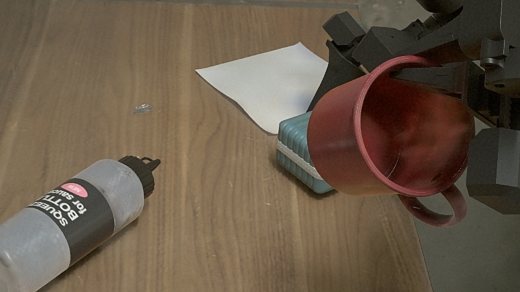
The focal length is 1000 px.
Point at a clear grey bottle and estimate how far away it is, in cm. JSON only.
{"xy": [32, 265], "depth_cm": 79.1}
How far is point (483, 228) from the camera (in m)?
1.820
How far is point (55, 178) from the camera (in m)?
0.964
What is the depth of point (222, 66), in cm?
115.5
